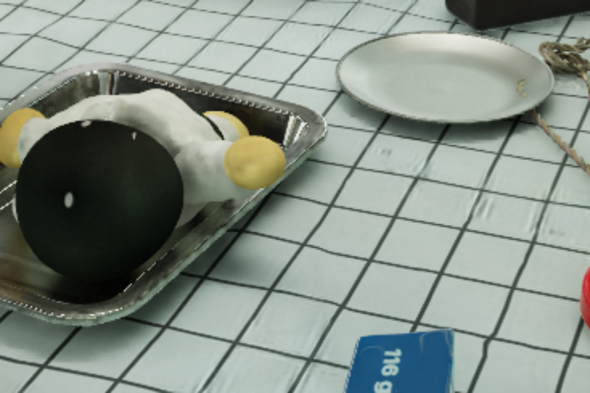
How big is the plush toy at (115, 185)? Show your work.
Real span ~ 12.9 cm
Edge pixels: (13, 203), (284, 157)
Apparent span = sqrt((284 - 13)**2 + (203 - 157)**2) = 275 px
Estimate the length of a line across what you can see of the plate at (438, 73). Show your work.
Real span ~ 13.5 cm
Edge pixels: (335, 77), (554, 77)
Apparent span = 554 - 335 = 219 px
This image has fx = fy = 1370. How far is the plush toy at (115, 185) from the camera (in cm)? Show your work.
Distance = focal length * real span / apparent span = 1370 * 12.9 / 275 = 64.3 cm
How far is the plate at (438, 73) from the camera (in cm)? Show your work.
Distance = focal length * real span / apparent span = 1370 * 13.5 / 219 = 84.5 cm
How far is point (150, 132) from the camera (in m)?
0.665
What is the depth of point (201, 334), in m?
0.632
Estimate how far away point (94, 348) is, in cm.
62.3
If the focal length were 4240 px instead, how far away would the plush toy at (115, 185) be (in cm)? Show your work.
Distance = focal length * real span / apparent span = 4240 * 12.9 / 275 = 198.9 cm
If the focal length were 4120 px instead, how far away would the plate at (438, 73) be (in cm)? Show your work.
Distance = focal length * real span / apparent span = 4120 * 13.5 / 219 = 254.0 cm
